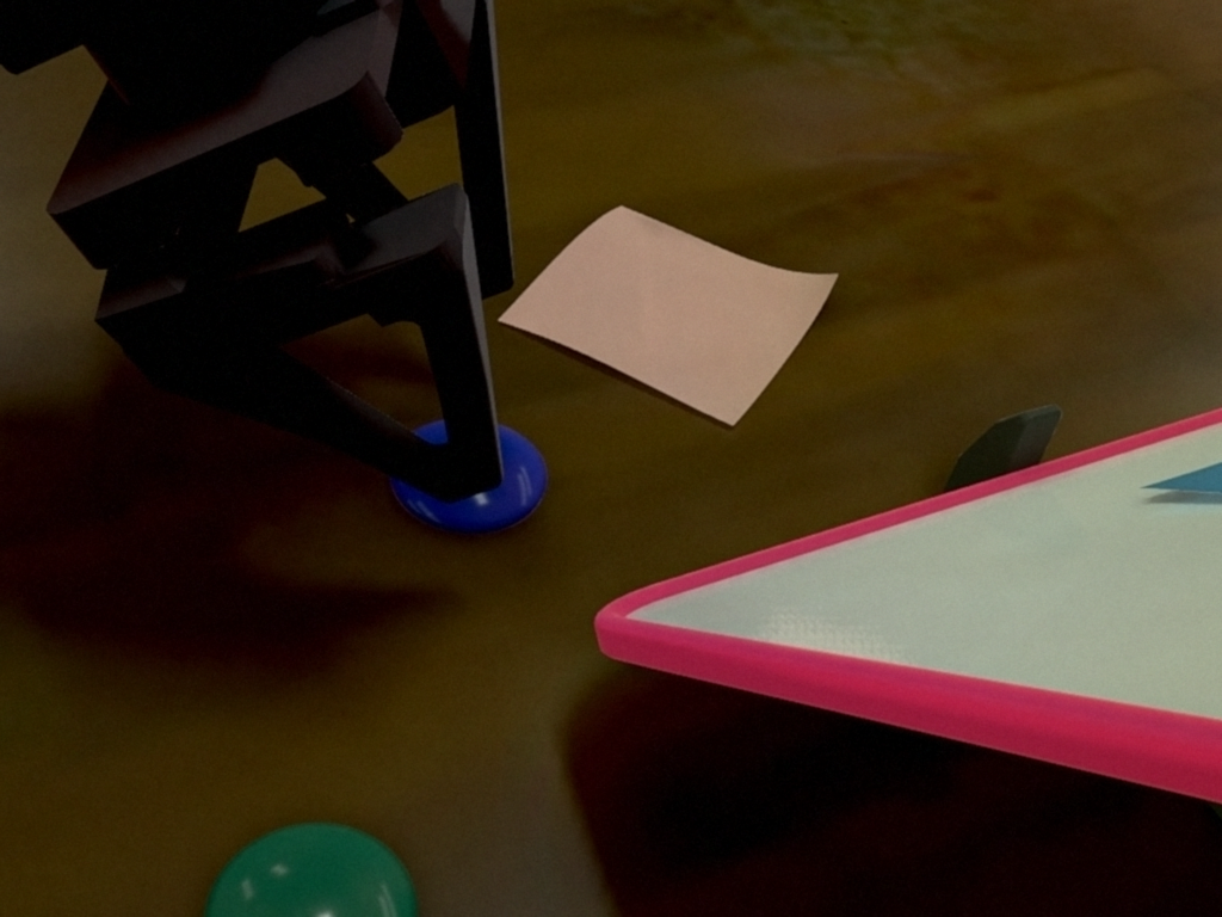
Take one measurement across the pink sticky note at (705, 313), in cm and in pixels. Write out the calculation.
Physical span ≈ 7.5 cm
Opposite edges: (563, 250), (791, 352)
Span in the image = √((791 − 563)² + (352 − 250)²) = 250 px
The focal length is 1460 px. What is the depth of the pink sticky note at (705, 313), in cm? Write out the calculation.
Distance from the camera = focal length × physical span / span in the image = 1460 × 7.5 / 250 = 43.8 cm
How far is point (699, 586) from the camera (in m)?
0.322
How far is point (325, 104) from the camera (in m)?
0.240
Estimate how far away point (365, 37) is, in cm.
25.2
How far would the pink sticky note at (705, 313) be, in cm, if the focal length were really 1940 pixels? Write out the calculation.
Distance from the camera = focal length × physical span / span in the image = 1940 × 7.5 / 250 = 58.2 cm
